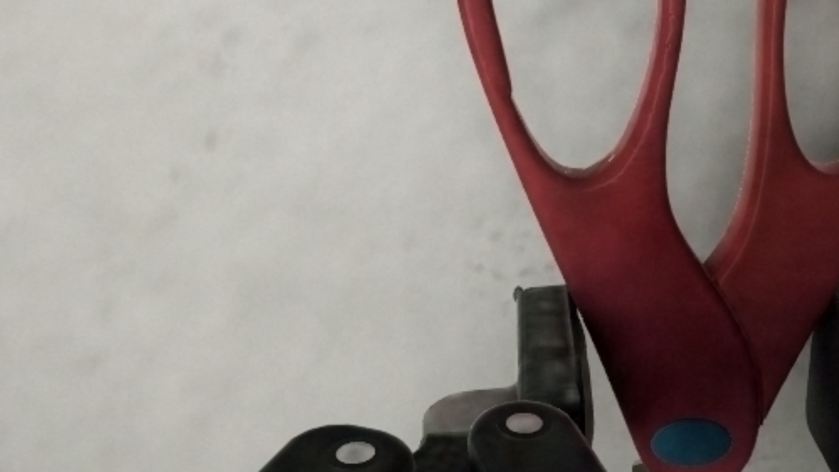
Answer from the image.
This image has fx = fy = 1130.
offset from gripper axis to the spot at pixel [643, 5]	Left 0 centimeters / up 4 centimeters
tool tip to the spot at pixel [643, 5] along axis	6 centimeters
measured fingertip distance to the spot at pixel [133, 343]	12 centimeters
